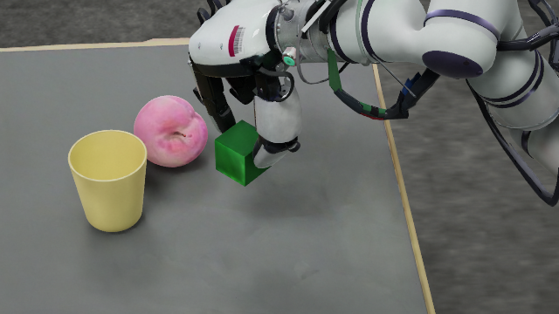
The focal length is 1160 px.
What's the distance to the spot at (256,72) from the camera position? Tell me briefly. 1.012 m.
What's the distance to the yellow cup at (110,182) from the camera position? Tell me briefly. 1.119 m.
What's the distance to the pink peach at (161,129) from the camera position? Tell me briefly. 1.209 m.
What's the distance to the spot at (123,56) from the camera position? Tell me briefly. 1.411 m.
What's the distance to the spot at (364,137) from the camera position? Tell me briefly. 1.302 m.
What's the distance to the spot at (184,242) from the camera position? Tell me briefly. 1.174 m.
